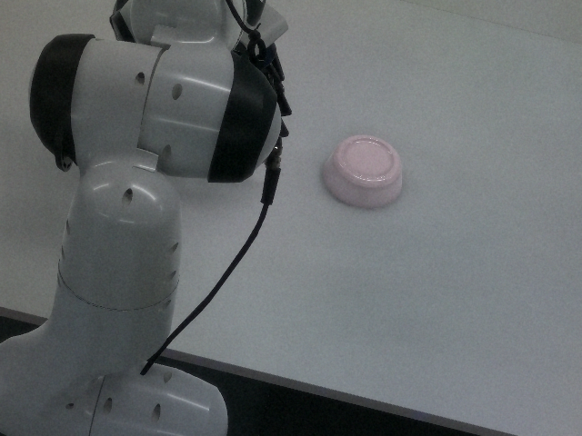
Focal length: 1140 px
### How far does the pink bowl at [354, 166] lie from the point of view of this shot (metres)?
1.66 m

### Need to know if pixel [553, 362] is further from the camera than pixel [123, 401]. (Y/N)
Y

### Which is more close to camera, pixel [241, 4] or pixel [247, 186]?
pixel [241, 4]

